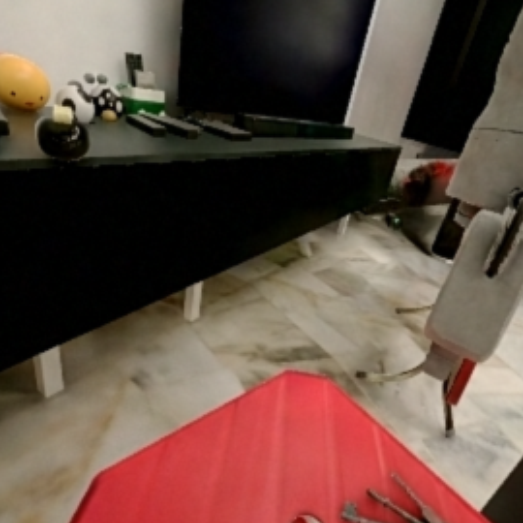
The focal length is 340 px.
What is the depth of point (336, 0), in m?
1.457
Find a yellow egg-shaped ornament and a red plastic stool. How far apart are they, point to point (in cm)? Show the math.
Yellow egg-shaped ornament: pixel (24, 76), depth: about 67.7 cm
Red plastic stool: pixel (214, 479), depth: about 27.6 cm
Difference across the image: about 72.1 cm
Depth difference = 67.7 - 27.6 = 40.1 cm
Distance = sqrt(difference across the image^2 + depth difference^2) = sqrt(72.1^2 + 40.1^2) = 82.5 cm
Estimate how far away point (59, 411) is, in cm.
75.4
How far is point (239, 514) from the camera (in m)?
0.258
